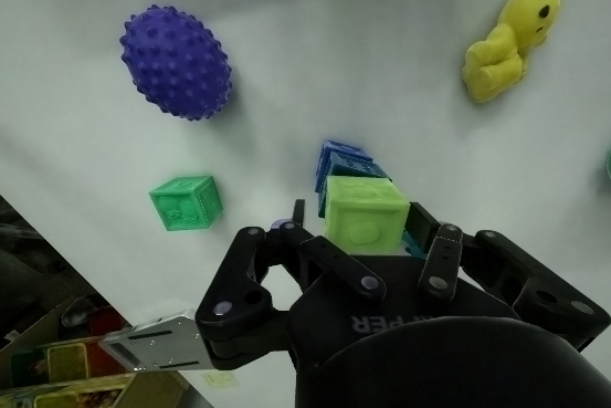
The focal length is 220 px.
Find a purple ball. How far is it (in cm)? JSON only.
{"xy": [151, 48], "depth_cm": 16.1}
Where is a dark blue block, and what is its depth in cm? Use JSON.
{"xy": [335, 163], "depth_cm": 18.6}
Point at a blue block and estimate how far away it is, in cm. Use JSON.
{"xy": [318, 180], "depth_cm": 24.4}
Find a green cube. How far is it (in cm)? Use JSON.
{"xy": [182, 212], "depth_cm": 26.3}
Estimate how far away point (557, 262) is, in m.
0.380
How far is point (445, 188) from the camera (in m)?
0.309
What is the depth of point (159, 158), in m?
0.283
